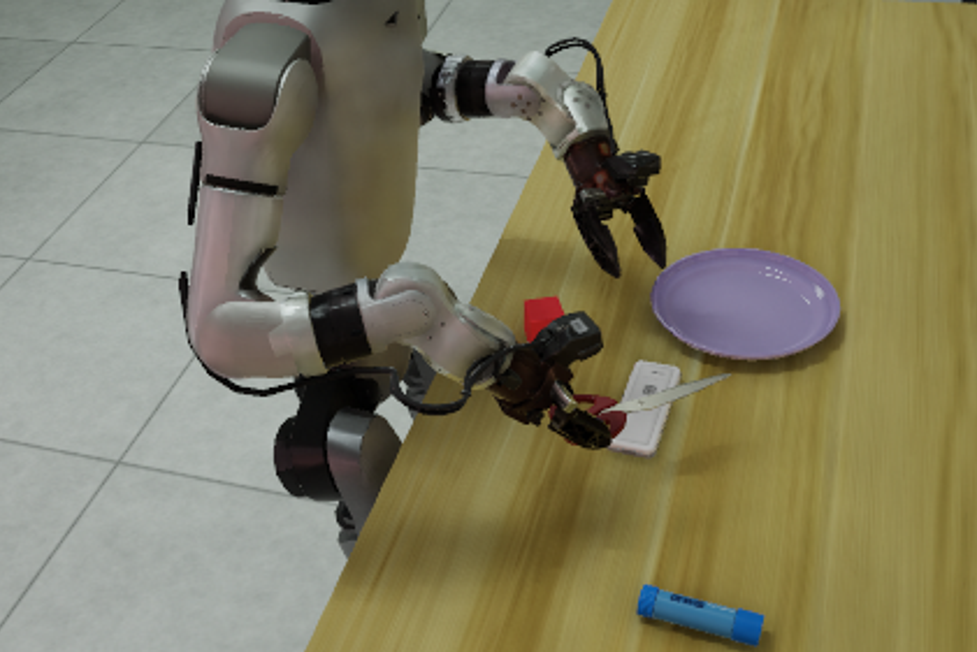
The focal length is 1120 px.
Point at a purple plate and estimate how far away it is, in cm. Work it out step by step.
Location: (732, 316)
Edge pixels: (650, 303), (840, 303)
Apparent size = 840 − 650 = 190 px
Actual size ≈ 19.7 cm
Depth = focal length × actual size ÷ apparent size = 1120 × 19.7 ÷ 190 = 116.1 cm
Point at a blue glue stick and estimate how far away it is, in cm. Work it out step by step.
Location: (711, 618)
Edge pixels: (638, 599), (760, 630)
Apparent size = √((760 − 638)² + (630 − 599)²) = 126 px
Actual size ≈ 9.8 cm
Depth = focal length × actual size ÷ apparent size = 1120 × 9.8 ÷ 126 = 87.1 cm
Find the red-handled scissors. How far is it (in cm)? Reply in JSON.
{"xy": [604, 404], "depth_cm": 101.4}
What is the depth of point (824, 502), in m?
1.01
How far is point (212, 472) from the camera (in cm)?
216.4
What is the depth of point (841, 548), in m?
0.97
